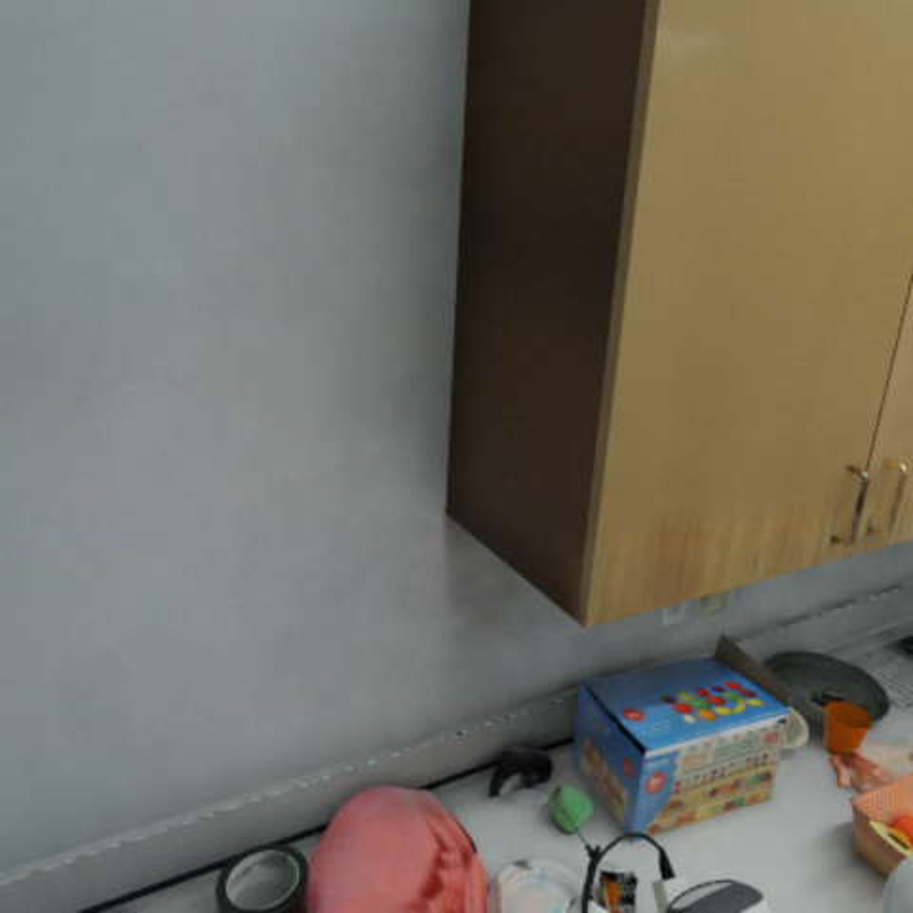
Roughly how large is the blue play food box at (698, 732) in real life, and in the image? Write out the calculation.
Actual size ≈ 36.9 cm
Edges: (580, 772), (789, 702)
Size in pixels = sqrt((789 - 580)^2 + (772 - 702)^2) = 220 px
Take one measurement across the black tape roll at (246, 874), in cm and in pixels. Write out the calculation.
Actual size ≈ 11.4 cm
Edges: (217, 878), (308, 878)
Size in pixels = 308 - 217 = 91 px
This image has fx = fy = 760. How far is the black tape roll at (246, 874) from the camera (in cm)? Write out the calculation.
Distance = focal length * actual size / size in pixels = 760 * 11.4 / 91 = 95.2 cm
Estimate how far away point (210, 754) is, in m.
1.051
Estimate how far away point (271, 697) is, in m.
1.072
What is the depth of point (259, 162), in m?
0.849
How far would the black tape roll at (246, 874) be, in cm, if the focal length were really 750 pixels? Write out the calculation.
Distance = focal length * actual size / size in pixels = 750 * 11.4 / 91 = 94.0 cm
